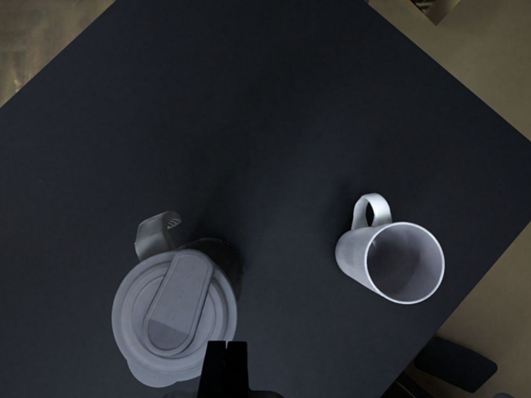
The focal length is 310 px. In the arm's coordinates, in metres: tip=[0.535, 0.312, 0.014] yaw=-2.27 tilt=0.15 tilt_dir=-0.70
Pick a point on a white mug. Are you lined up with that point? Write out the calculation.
White mug: pixel (362, 255)
Spot straight below the gripper: (232, 310)
Offset right in the image ≈ 0.134 m
Offset up in the image ≈ 0.030 m
Image right, in the arm's axes = (cos(yaw), sin(yaw)) = (cos(-2.27), sin(-2.27)) = (-0.644, -0.765)
Image up, in the arm's axes = (-sin(yaw), cos(yaw)) = (0.765, -0.644)
Move = offset right × image right + offset up × image up = 0.134 × (-0.644, -0.765) + 0.030 × (0.765, -0.644) = (-0.063, -0.122) m
Goal = tip + move = (0.535, 0.312) + (-0.063, -0.122) = (0.472, 0.190) m
Length of the move = √((-0.063)² + (-0.122)²) = 0.137 m
Lined up (within 0.02 m)? 0.137 ≥ 0.02, so no
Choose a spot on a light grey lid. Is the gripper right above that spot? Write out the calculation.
Light grey lid: pixel (175, 323)
Spot straight below the gripper: (232, 310)
Offset right in the image ≈ -0.040 m
Offset up in the image ≈ -0.007 m
Image right, in the arm's axes = (cos(yaw), sin(yaw)) = (cos(-2.27), sin(-2.27)) = (-0.644, -0.765)
Image up, in the arm's axes = (-sin(yaw), cos(yaw)) = (0.765, -0.644)
Move = offset right × image right + offset up × image up = -0.040 × (-0.644, -0.765) + (-0.007) × (0.765, -0.644) = (0.020, 0.035) m
Goal = tip + move = (0.535, 0.312) + (0.020, 0.035) = (0.555, 0.347) m
Length of the move = √(0.020² + 0.035²) = 0.040 m
Lined up (within 0.02 m)? 0.040 ≥ 0.02, so no
